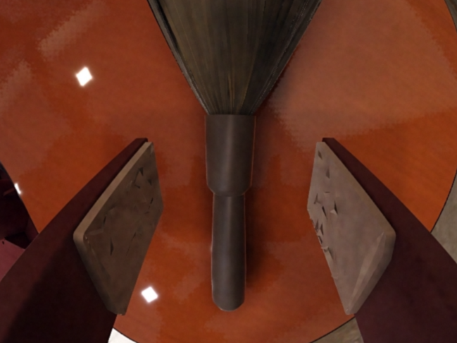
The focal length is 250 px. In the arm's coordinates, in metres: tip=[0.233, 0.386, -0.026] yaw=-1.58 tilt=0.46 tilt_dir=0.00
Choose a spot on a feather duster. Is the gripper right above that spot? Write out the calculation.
Feather duster: at (263, 1)
Spot straight below the gripper: (235, 175)
Gap right in the picture ≈ 0.009 m
Gap up in the picture ≈ 0.050 m
Picture right, in the arm's axes = (cos(yaw), sin(yaw)) = (cos(-1.58), sin(-1.58)) = (-0.009, -1.000)
Picture up, in the arm's axes = (-sin(yaw), cos(yaw)) = (1.000, -0.009)
Move = gap right × picture right + gap up × picture up = 0.009 × (-0.009, -1.000) + 0.050 × (1.000, -0.009) = (0.050, -0.009) m
Goal = tip + move = (0.233, 0.386) + (0.050, -0.009) = (0.283, 0.377) m
Distance to move = √(0.050² + (-0.009)²) = 0.051 m
Lined up (within 0.02 m)? 0.051 ≥ 0.02, so no
